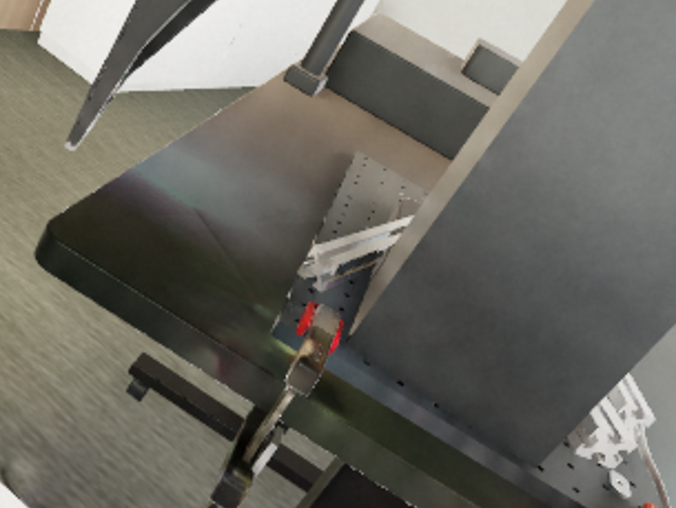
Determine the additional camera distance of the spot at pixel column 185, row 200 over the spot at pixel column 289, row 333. 10.0 cm
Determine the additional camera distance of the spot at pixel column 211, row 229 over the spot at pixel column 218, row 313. 9.4 cm
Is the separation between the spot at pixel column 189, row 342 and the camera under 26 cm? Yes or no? no
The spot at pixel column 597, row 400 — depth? 51.3 cm
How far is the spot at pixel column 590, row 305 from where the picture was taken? 49.5 cm
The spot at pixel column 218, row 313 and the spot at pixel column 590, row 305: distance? 21.9 cm
